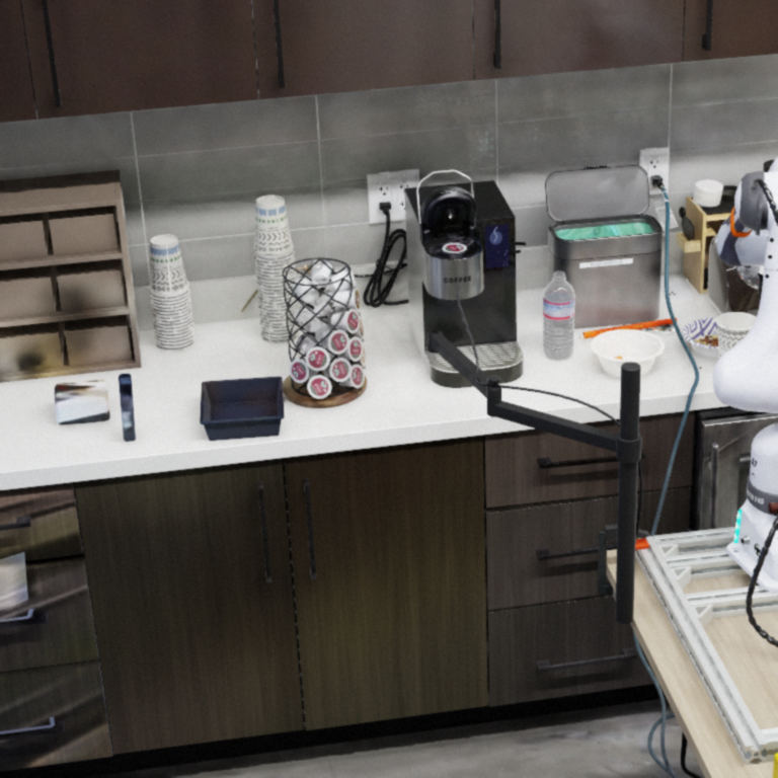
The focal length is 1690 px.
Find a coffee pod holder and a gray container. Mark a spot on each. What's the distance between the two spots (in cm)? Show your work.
Coffee pod holder: pixel (317, 369), depth: about 344.6 cm
Gray container: pixel (627, 261), depth: about 372.0 cm
Difference across the image: about 71.4 cm
Depth difference = 372.0 - 344.6 = 27.4 cm
Distance = sqrt(difference across the image^2 + depth difference^2) = sqrt(71.4^2 + 27.4^2) = 76.5 cm
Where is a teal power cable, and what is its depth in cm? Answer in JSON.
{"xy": [663, 206], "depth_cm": 386.4}
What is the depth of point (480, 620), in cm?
366.4
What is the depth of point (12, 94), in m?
3.280
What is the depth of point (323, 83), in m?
3.370
